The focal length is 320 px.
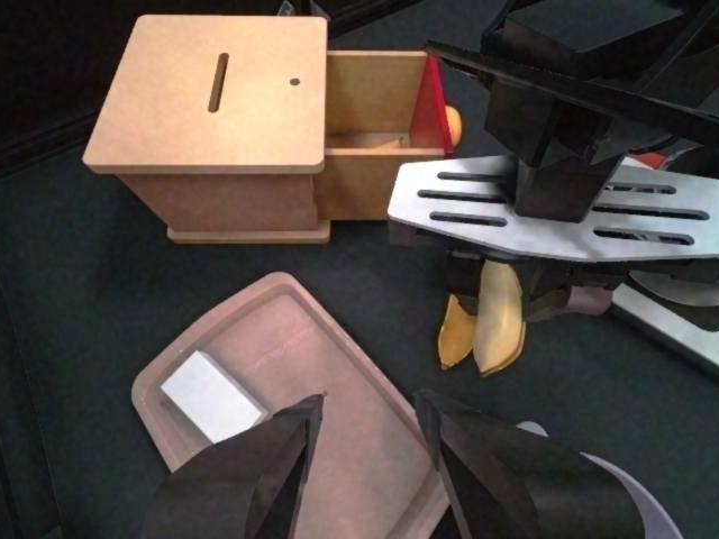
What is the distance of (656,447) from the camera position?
0.804 feet

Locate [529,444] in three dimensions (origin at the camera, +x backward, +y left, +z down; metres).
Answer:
(-0.081, -0.043, 0.044)

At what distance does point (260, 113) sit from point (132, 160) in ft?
0.276

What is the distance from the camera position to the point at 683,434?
0.250 m

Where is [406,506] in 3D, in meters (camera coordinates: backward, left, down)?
(-0.222, -0.032, 0.165)

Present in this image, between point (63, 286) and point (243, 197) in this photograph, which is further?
point (63, 286)

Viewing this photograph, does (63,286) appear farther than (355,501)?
Yes

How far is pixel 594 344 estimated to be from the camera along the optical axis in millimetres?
274

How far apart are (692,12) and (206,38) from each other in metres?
0.278

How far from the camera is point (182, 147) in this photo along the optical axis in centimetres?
19.8

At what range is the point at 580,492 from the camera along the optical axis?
0.063 m

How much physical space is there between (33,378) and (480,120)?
486mm

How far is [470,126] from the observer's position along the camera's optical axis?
1.195 ft

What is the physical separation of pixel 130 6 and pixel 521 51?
1.239 ft

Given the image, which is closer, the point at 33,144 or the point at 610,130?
the point at 610,130

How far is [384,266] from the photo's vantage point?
294 mm

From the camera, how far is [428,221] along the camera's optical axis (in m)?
0.157
